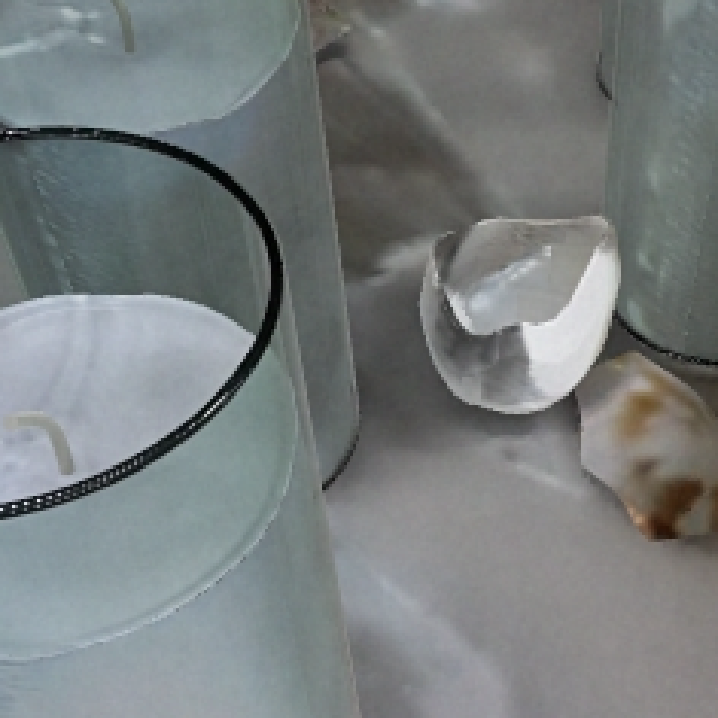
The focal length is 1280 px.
[request] what is distance of the plain candle jar at (41, 530) to the camera
Answer in inches. Tell me briefly.
[reply] The depth of the plain candle jar at (41, 530) is 5.6 in.
[request] what is distance of the surface at (649, 369) to the camera
Answer in inches. Tell me briefly.
[reply] The depth of the surface at (649, 369) is 13.1 in.
[request] what is distance of the surface at (108, 400) to the camera
Answer in inches. Tell me briefly.
[reply] The depth of the surface at (108, 400) is 7.7 in.
[request] what is distance of the broken eggshell at (503, 284) to the camera
Answer in inches. Tell me briefly.
[reply] The depth of the broken eggshell at (503, 284) is 13.6 in.
